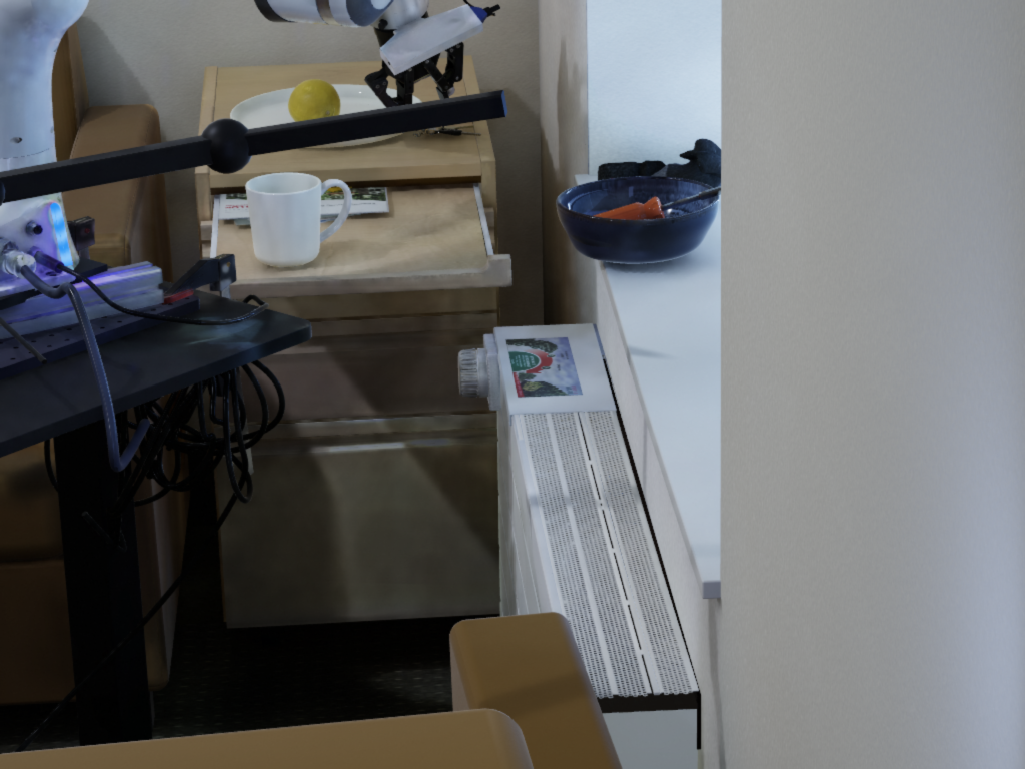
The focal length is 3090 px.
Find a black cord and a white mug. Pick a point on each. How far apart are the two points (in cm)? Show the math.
Black cord: at (212, 322), depth ≈ 336.1 cm
White mug: at (280, 218), depth ≈ 371.9 cm
Offset across the image ≈ 14.0 cm
Depth offset = 371.9 − 336.1 = 35.8 cm
Total distance = √(offset across the image² + depth offset²) = √(14.0² + 35.8²) = 38.4 cm
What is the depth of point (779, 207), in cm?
220.9
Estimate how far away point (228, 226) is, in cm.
392.7
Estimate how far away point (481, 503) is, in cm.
418.8
